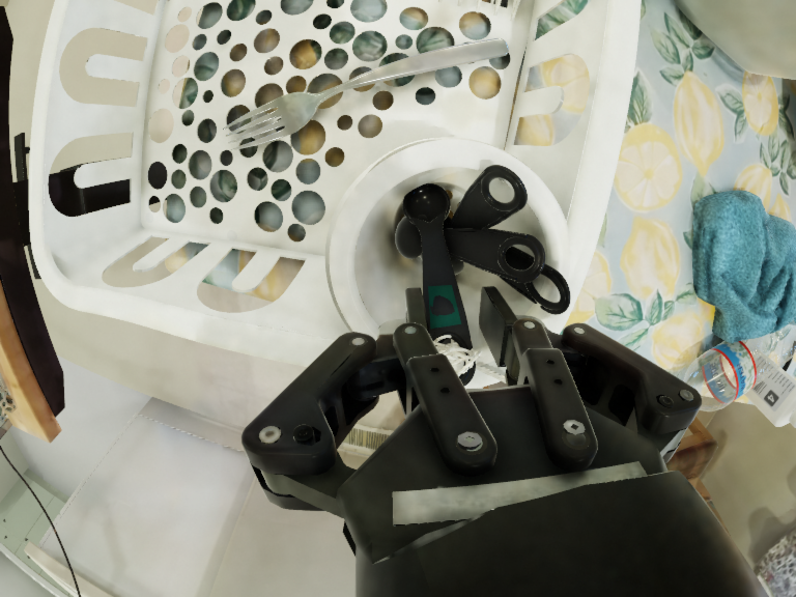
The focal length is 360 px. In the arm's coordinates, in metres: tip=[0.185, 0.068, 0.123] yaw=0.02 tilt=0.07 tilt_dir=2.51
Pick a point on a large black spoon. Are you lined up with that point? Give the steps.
Large black spoon: at (478, 203)
Going straight down, the gripper lands at: (444, 283)
Offset right in the image ≈ 0.015 m
Offset up in the image ≈ 0.046 m
Image right, in the arm's axes = (cos(yaw), sin(yaw)) = (cos(0.02), sin(0.02)) = (1.000, 0.020)
Image up, in the arm's axes = (-sin(yaw), cos(yaw)) = (-0.020, 1.000)
Move = offset right * image right + offset up * image up = 0.015 * (1.000, 0.020) + 0.046 * (-0.020, 1.000) = (0.014, 0.046) m
New position = tip + move = (0.185, 0.068) + (0.014, 0.046) = (0.199, 0.114) m
Length of the move = sqrt(0.014^2 + 0.046^2) = 0.048 m
Lined up (within 0.02 m)? 0.048 >= 0.02, so no
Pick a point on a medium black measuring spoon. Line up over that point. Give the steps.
Medium black measuring spoon: at (472, 251)
Going straight down, the gripper lands at: (444, 283)
Offset right in the image ≈ 0.014 m
Offset up in the image ≈ 0.018 m
Image right, in the arm's axes = (cos(yaw), sin(yaw)) = (cos(0.02), sin(0.02)) = (1.000, 0.020)
Image up, in the arm's axes = (-sin(yaw), cos(yaw)) = (-0.020, 1.000)
Move = offset right * image right + offset up * image up = 0.014 * (1.000, 0.020) + 0.018 * (-0.020, 1.000) = (0.014, 0.018) m
New position = tip + move = (0.185, 0.068) + (0.014, 0.018) = (0.199, 0.086) m
Length of the move = sqrt(0.014^2 + 0.018^2) = 0.023 m
Lined up before the move (within 0.02 m)? 0.023 >= 0.02, so no
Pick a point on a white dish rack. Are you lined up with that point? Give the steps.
White dish rack: at (364, 275)
Going straight down, the gripper lands at: (444, 283)
Offset right in the image ≈ -0.043 m
Offset up in the image ≈ 0.008 m
Image right, in the arm's axes = (cos(yaw), sin(yaw)) = (cos(0.02), sin(0.02)) = (1.000, 0.020)
Image up, in the arm's axes = (-sin(yaw), cos(yaw)) = (-0.020, 1.000)
Move = offset right * image right + offset up * image up = -0.043 * (1.000, 0.020) + 0.008 * (-0.020, 1.000) = (-0.043, 0.007) m
New position = tip + move = (0.185, 0.068) + (-0.043, 0.007) = (0.142, 0.075) m
Length of the move = sqrt((-0.043)^2 + 0.007^2) = 0.044 m
Lined up (within 0.02 m)? 0.044 >= 0.02, so no
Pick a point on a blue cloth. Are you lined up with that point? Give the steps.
Blue cloth: at (739, 253)
Going straight down, the gripper lands at: (444, 283)
Offset right in the image ≈ 0.277 m
Offset up in the image ≈ 0.017 m
Image right, in the arm's axes = (cos(yaw), sin(yaw)) = (cos(0.02), sin(0.02)) = (1.000, 0.020)
Image up, in the arm's axes = (-sin(yaw), cos(yaw)) = (-0.020, 1.000)
Move = offset right * image right + offset up * image up = 0.277 * (1.000, 0.020) + 0.017 * (-0.020, 1.000) = (0.277, 0.023) m
New position = tip + move = (0.185, 0.068) + (0.277, 0.023) = (0.462, 0.091) m
Length of the move = sqrt(0.277^2 + 0.023^2) = 0.278 m
Lined up (within 0.02 m)? 0.278 >= 0.02, so no
